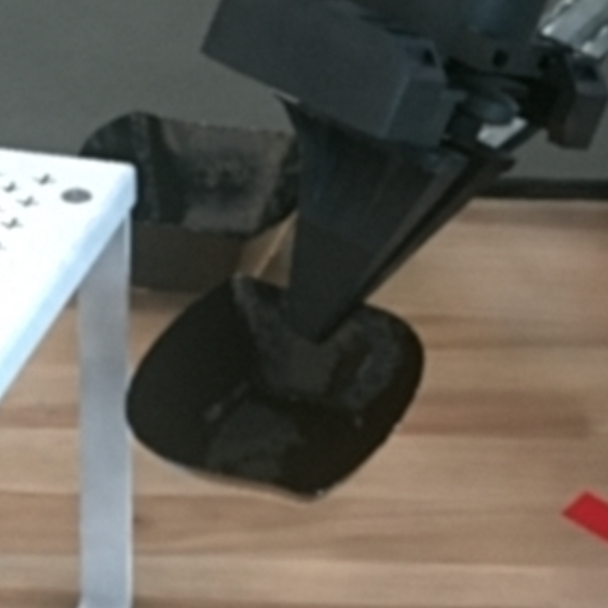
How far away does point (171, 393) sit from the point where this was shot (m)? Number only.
1.56

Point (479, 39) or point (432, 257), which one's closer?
point (479, 39)

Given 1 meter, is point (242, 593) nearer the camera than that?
no

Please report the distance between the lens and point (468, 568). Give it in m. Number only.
1.68

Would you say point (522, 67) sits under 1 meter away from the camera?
no

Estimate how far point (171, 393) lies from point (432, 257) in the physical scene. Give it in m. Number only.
0.34

